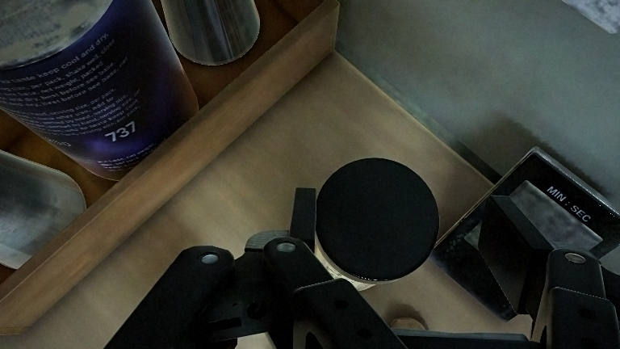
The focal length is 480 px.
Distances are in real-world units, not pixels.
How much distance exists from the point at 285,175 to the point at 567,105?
163mm

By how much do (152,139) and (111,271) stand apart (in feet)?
0.29

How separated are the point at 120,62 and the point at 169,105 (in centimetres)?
5.8

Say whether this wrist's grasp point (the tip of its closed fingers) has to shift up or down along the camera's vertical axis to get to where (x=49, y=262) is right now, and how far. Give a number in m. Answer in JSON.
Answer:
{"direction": "down", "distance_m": 0.031}

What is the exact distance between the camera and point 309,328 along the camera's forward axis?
9.5 centimetres

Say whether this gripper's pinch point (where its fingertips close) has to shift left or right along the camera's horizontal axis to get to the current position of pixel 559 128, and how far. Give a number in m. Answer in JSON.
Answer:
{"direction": "right", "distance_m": 0.093}

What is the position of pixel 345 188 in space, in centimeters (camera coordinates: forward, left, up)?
(19.4, -1.4, -0.6)

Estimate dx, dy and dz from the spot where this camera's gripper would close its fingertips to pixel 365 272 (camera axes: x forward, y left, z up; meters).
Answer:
(0.014, 0.010, -0.025)

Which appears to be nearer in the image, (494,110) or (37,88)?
(37,88)

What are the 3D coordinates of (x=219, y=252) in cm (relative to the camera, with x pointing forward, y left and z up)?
(11.7, 2.2, -1.9)

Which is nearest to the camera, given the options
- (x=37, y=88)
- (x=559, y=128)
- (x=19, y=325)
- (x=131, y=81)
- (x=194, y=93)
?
(x=37, y=88)

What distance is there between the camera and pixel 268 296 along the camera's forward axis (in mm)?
117

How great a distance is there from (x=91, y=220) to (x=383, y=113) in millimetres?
189

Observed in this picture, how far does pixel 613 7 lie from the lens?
16.5 centimetres

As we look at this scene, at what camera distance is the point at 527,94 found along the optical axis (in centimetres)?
23.7

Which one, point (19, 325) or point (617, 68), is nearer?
point (617, 68)

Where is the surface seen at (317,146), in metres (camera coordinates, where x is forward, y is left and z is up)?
(0.312, -0.005, 0.018)

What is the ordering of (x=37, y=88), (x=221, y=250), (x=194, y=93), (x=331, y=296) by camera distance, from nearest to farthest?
(x=331, y=296) → (x=221, y=250) → (x=37, y=88) → (x=194, y=93)

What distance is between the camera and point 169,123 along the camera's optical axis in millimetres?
259

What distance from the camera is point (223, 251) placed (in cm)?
11.7

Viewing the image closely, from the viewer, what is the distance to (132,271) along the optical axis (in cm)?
28.7

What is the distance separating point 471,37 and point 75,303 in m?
0.27

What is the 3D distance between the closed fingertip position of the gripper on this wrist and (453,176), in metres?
0.15

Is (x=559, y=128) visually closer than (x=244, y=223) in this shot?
Yes

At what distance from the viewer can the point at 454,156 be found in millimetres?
312

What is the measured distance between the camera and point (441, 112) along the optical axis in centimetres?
30.9
